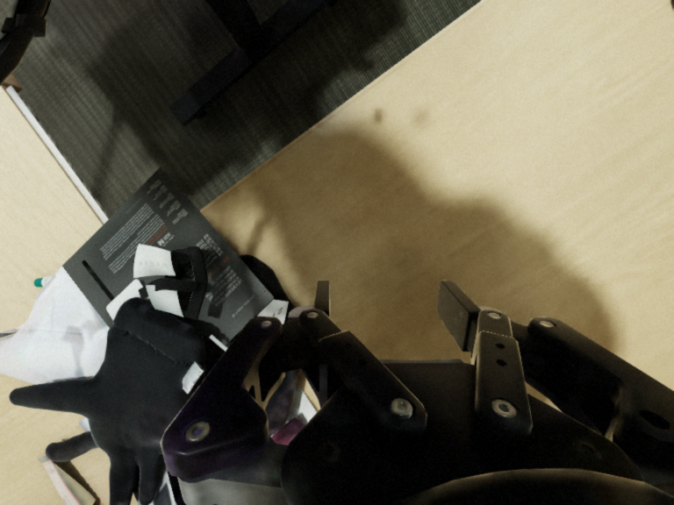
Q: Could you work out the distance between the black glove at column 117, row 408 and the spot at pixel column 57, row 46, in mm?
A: About 1344 mm
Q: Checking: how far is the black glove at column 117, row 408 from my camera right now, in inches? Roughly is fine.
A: About 9 in
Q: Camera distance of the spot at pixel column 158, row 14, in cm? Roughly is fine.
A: About 92 cm
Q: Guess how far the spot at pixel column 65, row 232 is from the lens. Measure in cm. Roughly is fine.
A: About 33 cm
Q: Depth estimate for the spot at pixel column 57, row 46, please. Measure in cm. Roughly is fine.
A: About 95 cm
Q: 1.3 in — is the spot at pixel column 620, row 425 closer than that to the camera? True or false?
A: False
